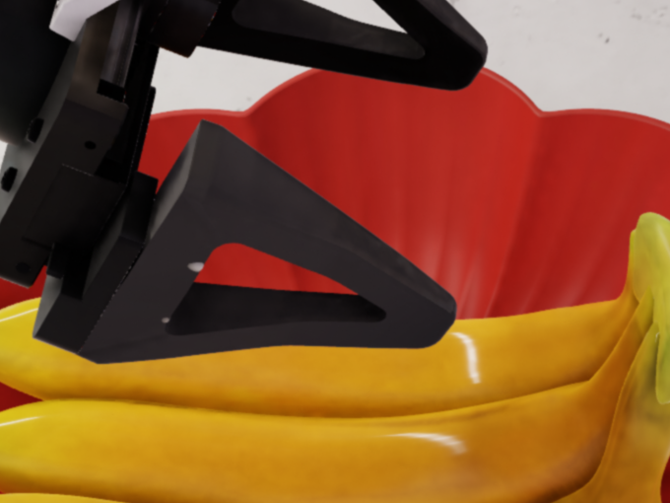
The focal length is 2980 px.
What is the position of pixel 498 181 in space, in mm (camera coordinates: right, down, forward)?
(47, -20, 853)

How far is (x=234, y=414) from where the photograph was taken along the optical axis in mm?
794

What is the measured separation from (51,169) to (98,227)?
2.0cm

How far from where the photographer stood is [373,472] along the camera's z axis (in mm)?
778

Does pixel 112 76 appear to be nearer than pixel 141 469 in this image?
Yes

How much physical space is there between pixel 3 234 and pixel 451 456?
0.17 metres

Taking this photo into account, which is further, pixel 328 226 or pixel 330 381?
pixel 330 381

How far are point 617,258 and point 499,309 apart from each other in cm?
3.7

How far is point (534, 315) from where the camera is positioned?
0.79 meters

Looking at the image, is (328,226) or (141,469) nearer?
(328,226)

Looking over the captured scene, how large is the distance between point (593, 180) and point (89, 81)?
0.25 metres

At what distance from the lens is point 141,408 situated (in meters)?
0.79

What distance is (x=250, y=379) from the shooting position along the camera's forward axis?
796mm

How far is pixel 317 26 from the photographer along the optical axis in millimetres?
726

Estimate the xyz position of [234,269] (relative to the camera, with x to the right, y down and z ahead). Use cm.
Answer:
(-2.9, 0.5, 86.5)

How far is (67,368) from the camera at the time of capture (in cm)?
78.7

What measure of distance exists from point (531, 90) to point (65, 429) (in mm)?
214

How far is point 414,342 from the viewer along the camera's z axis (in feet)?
2.20

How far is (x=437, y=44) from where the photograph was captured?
0.72 meters

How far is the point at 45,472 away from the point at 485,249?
0.15 m

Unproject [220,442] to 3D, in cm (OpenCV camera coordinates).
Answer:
(-3.0, 5.0, 78.3)
